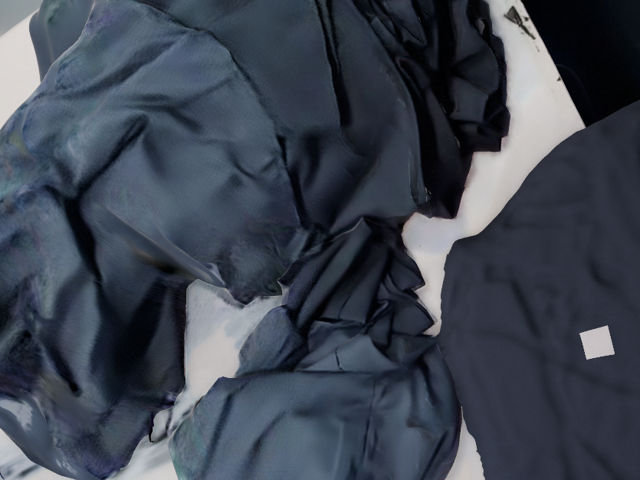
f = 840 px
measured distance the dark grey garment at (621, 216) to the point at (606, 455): 25 cm
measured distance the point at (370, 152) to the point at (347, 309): 19 cm
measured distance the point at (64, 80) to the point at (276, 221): 31 cm
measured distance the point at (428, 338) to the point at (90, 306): 42 cm
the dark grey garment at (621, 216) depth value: 90 cm
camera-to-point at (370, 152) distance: 100 cm
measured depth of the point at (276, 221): 98 cm
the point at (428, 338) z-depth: 99 cm
